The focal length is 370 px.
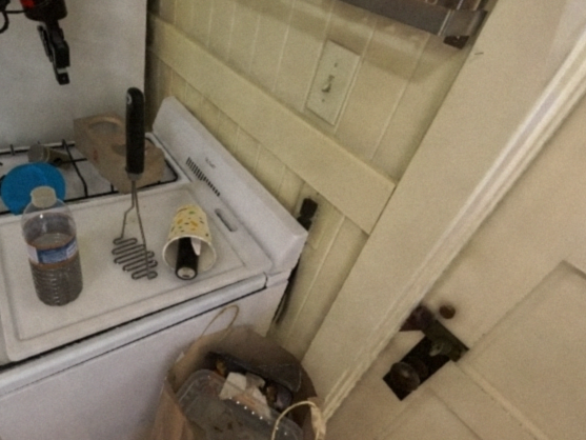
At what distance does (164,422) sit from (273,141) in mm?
536

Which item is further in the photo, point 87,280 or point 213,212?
point 213,212

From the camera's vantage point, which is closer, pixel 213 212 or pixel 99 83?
pixel 213 212

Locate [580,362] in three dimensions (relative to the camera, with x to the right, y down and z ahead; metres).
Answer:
(0.388, 0.199, 0.605)

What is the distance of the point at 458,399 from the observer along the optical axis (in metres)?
0.759

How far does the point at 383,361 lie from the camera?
2.851 feet

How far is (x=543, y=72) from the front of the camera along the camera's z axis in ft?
1.351

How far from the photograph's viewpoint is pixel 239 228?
75.2 centimetres

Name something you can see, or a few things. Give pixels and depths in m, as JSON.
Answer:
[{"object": "water bottle", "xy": [59, 254], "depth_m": 0.435}]

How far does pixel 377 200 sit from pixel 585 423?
43.6 centimetres

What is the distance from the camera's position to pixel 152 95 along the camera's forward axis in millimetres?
1119

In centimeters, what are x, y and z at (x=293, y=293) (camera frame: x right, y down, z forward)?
(-1.8, 16.6, 85.9)

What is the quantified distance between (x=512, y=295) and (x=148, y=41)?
1047 millimetres

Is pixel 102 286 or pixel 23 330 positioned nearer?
pixel 23 330

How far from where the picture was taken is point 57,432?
23.45 inches

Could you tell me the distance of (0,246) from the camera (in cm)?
54.2

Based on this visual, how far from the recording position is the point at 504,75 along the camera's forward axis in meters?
0.435

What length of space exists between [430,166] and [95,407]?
26.92 inches
